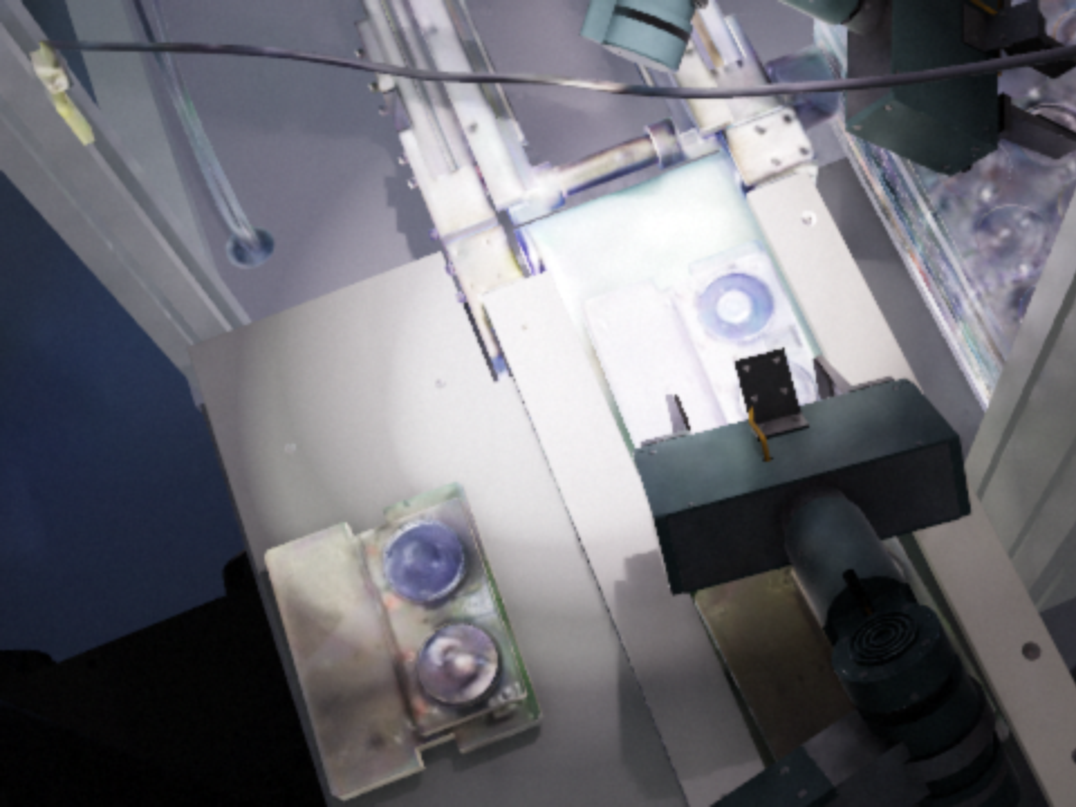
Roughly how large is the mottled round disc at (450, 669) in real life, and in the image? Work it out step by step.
Physical size ≈ 4.5 cm
Opposite edges: (428, 692), (486, 634)
Apparent size = √((486 − 428)² + (692 − 634)²) = 82 px
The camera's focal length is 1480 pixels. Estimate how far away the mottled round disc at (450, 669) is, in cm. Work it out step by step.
Depth = focal length × physical size / apparent size = 1480 × 4.5 / 82 = 81.2 cm
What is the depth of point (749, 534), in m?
0.699
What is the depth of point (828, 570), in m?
0.622
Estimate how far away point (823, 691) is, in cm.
83.0
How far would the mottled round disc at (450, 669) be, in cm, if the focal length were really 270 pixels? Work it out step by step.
Depth = focal length × physical size / apparent size = 270 × 4.5 / 82 = 14.8 cm
